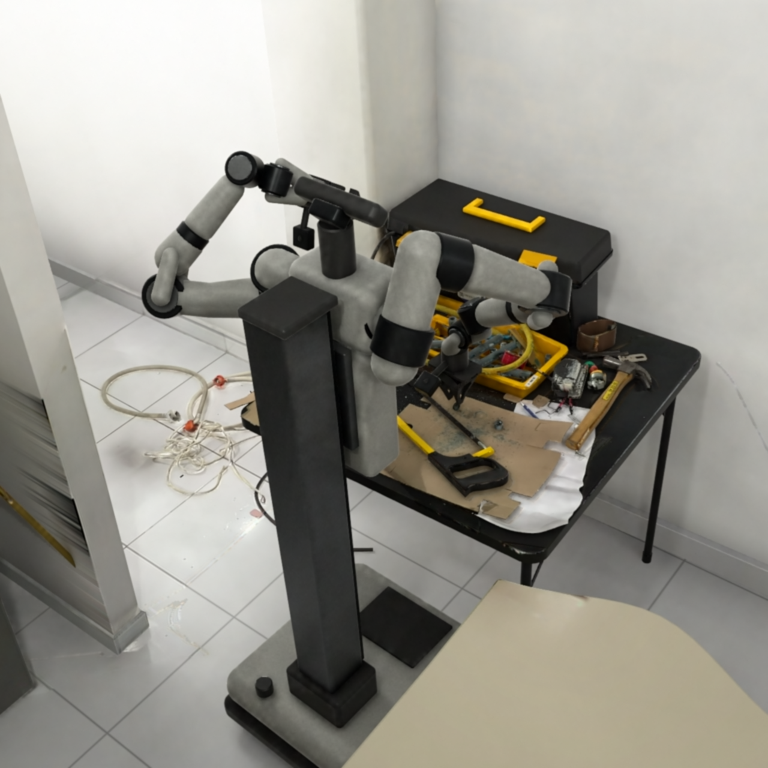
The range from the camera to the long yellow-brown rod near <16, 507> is 2.37 m.
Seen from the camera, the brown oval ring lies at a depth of 2.40 m.
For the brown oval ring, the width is 0.09 m.
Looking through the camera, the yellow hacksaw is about 2.07 m away.
